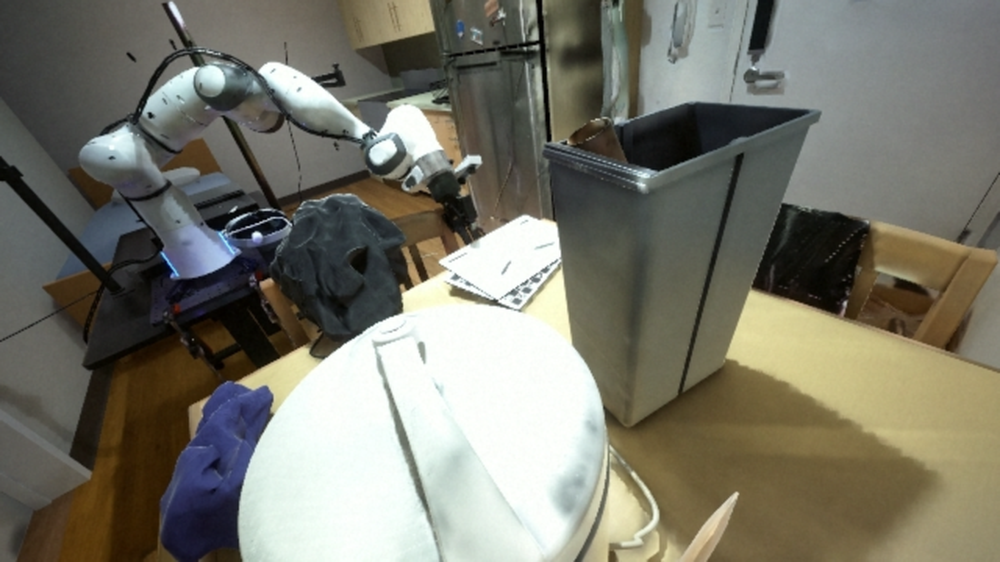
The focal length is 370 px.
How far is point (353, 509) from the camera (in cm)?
22.4
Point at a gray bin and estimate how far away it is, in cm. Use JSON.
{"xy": [625, 247], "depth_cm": 33.4}
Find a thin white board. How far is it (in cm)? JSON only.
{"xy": [477, 263], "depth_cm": 84.1}
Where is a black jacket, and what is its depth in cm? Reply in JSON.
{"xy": [360, 247], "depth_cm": 75.4}
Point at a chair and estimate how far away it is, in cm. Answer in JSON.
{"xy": [914, 248], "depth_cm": 57.7}
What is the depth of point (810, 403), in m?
0.48
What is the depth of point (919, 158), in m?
1.40
